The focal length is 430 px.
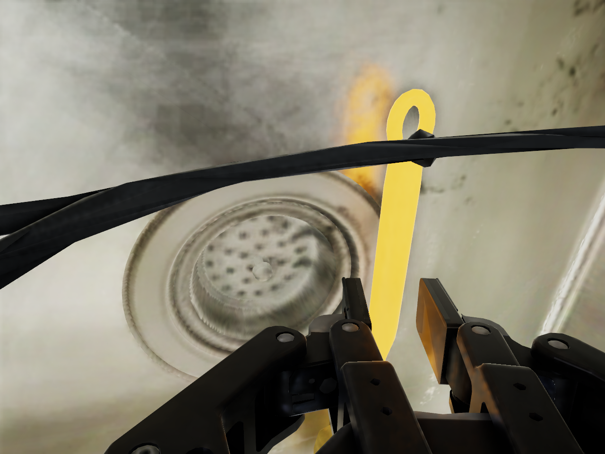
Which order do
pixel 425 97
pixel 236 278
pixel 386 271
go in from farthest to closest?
pixel 236 278
pixel 386 271
pixel 425 97

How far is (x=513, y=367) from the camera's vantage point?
99 mm

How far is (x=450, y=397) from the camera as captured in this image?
0.128m

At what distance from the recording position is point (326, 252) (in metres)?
0.199

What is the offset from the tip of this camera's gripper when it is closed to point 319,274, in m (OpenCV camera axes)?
(-0.025, -0.006, 0.040)

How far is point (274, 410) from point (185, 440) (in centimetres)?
4.1

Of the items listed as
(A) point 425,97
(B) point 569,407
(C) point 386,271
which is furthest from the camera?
(C) point 386,271

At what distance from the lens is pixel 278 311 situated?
0.213m

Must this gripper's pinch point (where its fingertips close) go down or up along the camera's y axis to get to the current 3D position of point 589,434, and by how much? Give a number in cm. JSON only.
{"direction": "down", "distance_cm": 2.6}

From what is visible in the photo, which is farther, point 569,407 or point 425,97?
point 425,97

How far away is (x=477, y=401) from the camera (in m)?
0.101

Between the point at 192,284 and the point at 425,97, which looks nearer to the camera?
the point at 425,97

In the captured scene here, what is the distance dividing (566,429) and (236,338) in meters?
0.142

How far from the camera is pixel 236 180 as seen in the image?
0.214ft

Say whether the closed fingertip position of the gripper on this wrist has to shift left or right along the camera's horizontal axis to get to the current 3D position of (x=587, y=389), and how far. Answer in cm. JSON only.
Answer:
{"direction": "right", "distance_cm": 4.1}

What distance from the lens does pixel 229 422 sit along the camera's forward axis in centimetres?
9.4

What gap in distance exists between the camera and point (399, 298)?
0.176 m

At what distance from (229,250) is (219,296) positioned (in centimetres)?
2.5

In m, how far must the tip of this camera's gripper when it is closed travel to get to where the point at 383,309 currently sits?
0.009

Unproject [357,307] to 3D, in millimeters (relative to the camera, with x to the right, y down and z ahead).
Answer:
(18, 26, 141)

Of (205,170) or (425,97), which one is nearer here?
(205,170)

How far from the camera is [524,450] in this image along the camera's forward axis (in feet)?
0.248

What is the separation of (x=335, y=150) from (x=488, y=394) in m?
0.064

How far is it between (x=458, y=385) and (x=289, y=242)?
10.2 cm

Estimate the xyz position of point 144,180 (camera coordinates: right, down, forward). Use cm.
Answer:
(-2.2, -0.6, 5.9)

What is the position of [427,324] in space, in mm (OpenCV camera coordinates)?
(44, 34, 153)

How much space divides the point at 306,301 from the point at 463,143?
14.8 cm
